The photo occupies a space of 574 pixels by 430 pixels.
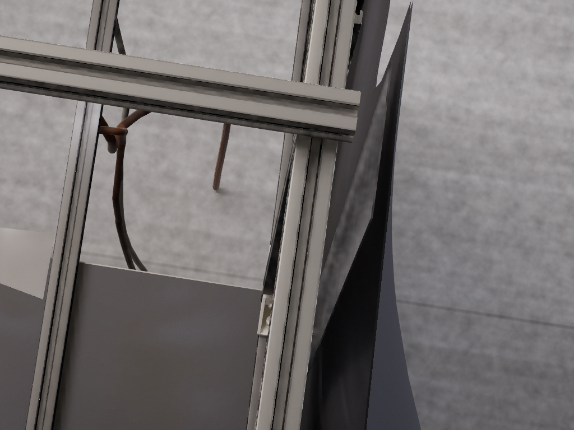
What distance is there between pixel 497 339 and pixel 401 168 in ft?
0.76

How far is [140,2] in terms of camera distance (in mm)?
2501

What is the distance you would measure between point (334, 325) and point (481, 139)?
1.00m

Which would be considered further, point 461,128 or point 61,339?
point 461,128

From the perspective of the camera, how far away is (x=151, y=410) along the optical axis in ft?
5.35

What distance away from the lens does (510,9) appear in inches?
99.44

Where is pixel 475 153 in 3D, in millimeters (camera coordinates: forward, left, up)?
(2476, -222, 73)

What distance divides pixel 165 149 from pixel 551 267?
1.549 feet

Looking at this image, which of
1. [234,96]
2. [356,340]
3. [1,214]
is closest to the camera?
[234,96]

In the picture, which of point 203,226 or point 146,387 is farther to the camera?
point 203,226

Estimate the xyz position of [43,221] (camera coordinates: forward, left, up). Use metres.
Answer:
(2.424, 0.282, -0.008)

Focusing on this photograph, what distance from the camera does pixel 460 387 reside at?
7.883ft

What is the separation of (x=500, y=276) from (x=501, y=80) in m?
0.24

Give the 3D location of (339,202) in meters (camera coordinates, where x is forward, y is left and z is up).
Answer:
(1.506, -0.038, 0.009)

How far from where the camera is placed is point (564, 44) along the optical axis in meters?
2.52

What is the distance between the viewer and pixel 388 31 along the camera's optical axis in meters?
2.51

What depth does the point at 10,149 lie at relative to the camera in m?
2.44

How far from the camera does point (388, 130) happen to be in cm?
115.4

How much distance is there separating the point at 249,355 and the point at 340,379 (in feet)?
0.56

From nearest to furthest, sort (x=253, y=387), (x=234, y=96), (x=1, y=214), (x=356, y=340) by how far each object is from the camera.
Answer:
(x=234, y=96), (x=356, y=340), (x=253, y=387), (x=1, y=214)

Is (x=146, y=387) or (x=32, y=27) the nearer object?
(x=146, y=387)

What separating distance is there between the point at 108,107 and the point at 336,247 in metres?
1.12

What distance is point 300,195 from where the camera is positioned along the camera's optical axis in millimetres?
980
